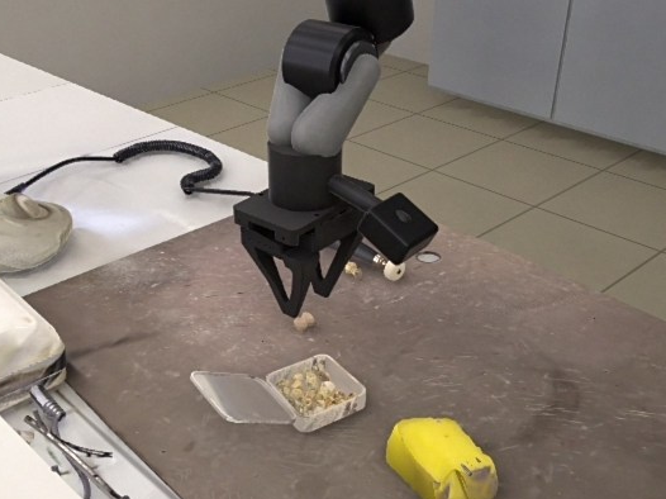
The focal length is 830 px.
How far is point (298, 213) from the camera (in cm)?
62.0
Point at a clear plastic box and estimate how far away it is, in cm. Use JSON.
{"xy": [227, 388], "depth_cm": 59.1}
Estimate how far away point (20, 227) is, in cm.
80.3
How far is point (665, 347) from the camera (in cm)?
66.5
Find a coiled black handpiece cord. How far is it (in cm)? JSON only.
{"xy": [129, 152], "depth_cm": 104.1}
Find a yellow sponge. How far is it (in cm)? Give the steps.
Position in the image: (432, 450)
Edge pixels: (414, 490), (469, 437)
Apparent size = √((469 − 414)² + (490 − 437)²) = 76 px
Physical size ≈ 5.2 cm
Distance from the camera = focal length × physical size / apparent size = 830 × 5.2 / 76 = 56.8 cm
